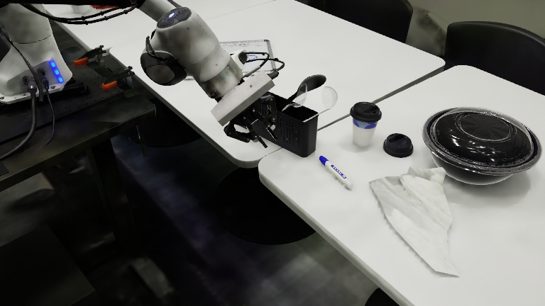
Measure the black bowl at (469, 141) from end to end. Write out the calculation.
Actual span ≈ 26.3 cm
Opposite edges: (425, 145), (541, 145)
Span in the image = 541 − 425 = 116 px
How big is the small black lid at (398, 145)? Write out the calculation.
Actual span ≈ 7.6 cm
Opposite edges: (382, 145), (412, 145)
Span in the image = 412 − 382 = 30 px
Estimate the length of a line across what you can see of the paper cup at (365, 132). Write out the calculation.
Actual span ≈ 5.5 cm
Opposite edges: (352, 131), (373, 134)
Span in the image = √((373 − 352)² + (134 − 131)²) = 21 px
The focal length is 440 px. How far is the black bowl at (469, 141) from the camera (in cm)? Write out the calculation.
Distance = focal length × actual span ÷ span in the image = 440 × 26.3 ÷ 116 = 99.8 cm
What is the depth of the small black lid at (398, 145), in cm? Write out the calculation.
Distance = focal length × actual span ÷ span in the image = 440 × 7.6 ÷ 30 = 111.5 cm
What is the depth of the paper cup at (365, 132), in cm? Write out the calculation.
Distance = focal length × actual span ÷ span in the image = 440 × 5.5 ÷ 21 = 115.2 cm
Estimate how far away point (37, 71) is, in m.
1.24
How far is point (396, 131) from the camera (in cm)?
123.5
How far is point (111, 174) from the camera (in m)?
1.58
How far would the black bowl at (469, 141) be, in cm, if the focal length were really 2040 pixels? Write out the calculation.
Distance = focal length × actual span ÷ span in the image = 2040 × 26.3 ÷ 116 = 462.5 cm
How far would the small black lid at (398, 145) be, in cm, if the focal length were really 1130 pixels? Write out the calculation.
Distance = focal length × actual span ÷ span in the image = 1130 × 7.6 ÷ 30 = 286.3 cm
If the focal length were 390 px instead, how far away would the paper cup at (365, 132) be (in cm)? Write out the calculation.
Distance = focal length × actual span ÷ span in the image = 390 × 5.5 ÷ 21 = 102.1 cm
